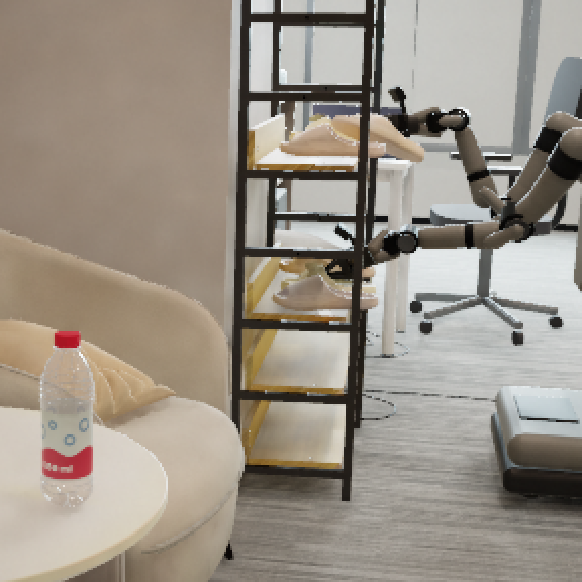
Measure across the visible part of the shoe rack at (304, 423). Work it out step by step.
Actual span ≈ 129.3 cm
Edges: (301, 476), (313, 12)
Apparent span = sqrt((313 - 301)^2 + (476 - 12)^2) = 464 px
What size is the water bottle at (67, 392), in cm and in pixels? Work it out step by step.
Actual span ≈ 20.6 cm
Edges: (67, 331), (67, 503)
Apparent span = 503 - 331 = 172 px
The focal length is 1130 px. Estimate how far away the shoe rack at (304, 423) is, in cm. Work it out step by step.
Depth = focal length * actual span / apparent span = 1130 * 129.3 / 464 = 314.9 cm
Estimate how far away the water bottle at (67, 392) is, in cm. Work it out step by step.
Depth = focal length * actual span / apparent span = 1130 * 20.6 / 172 = 135.3 cm
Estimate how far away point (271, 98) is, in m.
2.664
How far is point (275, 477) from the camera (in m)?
3.012
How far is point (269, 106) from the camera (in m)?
3.324
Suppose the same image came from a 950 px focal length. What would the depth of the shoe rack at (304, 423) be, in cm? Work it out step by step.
Depth = focal length * actual span / apparent span = 950 * 129.3 / 464 = 264.7 cm
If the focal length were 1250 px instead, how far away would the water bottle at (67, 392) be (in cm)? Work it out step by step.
Depth = focal length * actual span / apparent span = 1250 * 20.6 / 172 = 149.7 cm
